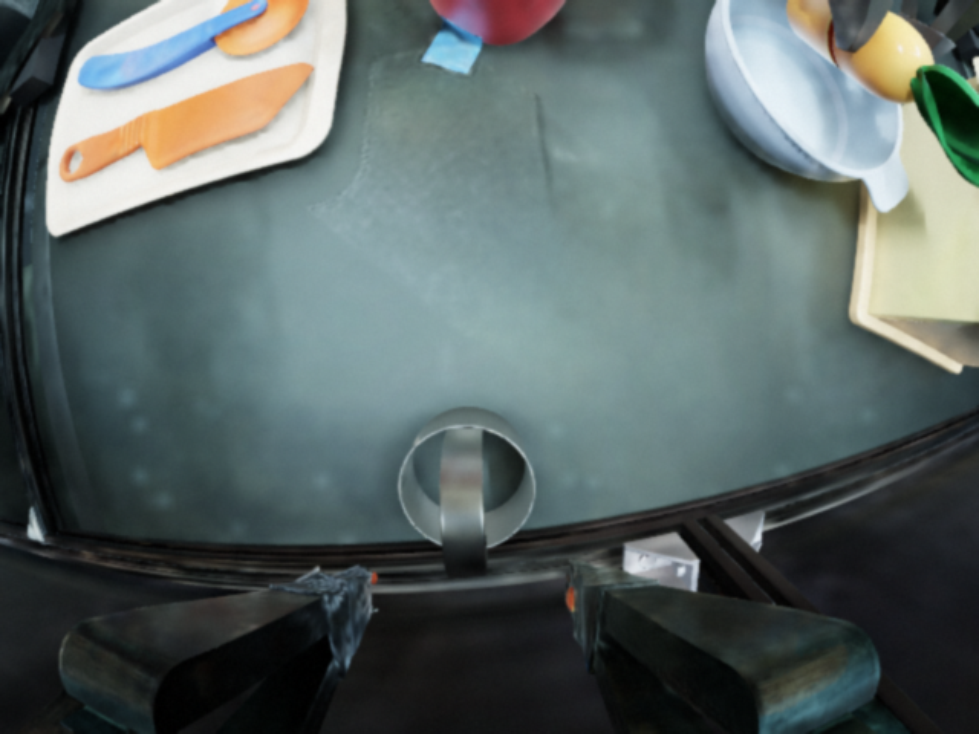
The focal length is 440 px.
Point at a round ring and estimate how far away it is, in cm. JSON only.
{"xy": [462, 433], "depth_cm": 16.1}
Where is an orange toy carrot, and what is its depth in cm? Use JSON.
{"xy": [877, 61], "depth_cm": 8.9}
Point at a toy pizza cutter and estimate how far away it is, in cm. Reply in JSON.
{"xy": [233, 34], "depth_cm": 16.6}
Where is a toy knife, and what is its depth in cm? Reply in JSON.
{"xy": [191, 130], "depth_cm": 17.3}
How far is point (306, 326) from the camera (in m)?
0.197
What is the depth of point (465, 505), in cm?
13.2
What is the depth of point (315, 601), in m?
0.073
